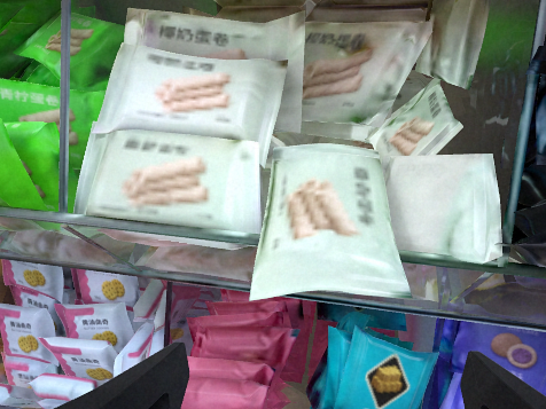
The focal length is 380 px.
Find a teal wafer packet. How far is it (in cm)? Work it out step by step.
Location: (367, 400)
Edges: (342, 371), (424, 391)
Size in pixels = √((424 − 342)² + (391 − 371)²) = 84 px
Actual size ≈ 5.9 cm
Distance = focal length × actual size / size in pixels = 380 × 5.9 / 84 = 26.7 cm
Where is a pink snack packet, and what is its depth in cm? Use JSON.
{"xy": [207, 401], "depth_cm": 27.5}
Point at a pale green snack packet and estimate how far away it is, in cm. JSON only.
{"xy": [319, 251], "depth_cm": 14.7}
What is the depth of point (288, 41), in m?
0.21
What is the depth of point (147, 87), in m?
0.18
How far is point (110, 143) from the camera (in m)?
0.18
